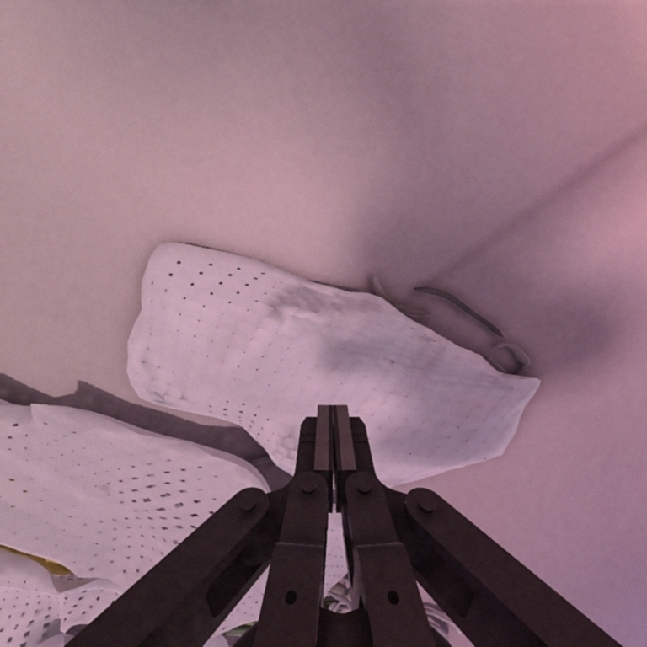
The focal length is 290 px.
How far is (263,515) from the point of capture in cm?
8.5

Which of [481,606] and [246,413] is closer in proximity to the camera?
[481,606]

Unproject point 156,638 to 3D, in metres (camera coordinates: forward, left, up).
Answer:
(0.064, 0.036, -0.069)

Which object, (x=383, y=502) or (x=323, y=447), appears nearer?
(x=383, y=502)

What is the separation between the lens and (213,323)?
0.18 meters

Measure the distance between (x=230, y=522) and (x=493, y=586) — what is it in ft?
0.22

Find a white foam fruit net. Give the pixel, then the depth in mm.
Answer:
(383, 333), 191 mm

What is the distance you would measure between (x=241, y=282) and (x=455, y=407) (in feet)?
0.56

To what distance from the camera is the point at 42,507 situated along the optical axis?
248 millimetres

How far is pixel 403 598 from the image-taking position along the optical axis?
6.3 cm

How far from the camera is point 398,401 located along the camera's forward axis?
0.20 m

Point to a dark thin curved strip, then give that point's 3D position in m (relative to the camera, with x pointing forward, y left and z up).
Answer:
(428, 290), at (0.199, -0.071, 0.023)

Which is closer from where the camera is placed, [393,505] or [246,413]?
[393,505]

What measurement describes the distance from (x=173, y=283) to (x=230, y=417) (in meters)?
0.11

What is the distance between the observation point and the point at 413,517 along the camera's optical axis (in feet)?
0.28

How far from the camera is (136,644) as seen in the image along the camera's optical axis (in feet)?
0.20

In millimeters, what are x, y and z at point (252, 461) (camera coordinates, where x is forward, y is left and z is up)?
(263, 64, -124)

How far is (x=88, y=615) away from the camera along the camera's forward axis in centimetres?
31.1

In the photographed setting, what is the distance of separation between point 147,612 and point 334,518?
204 millimetres
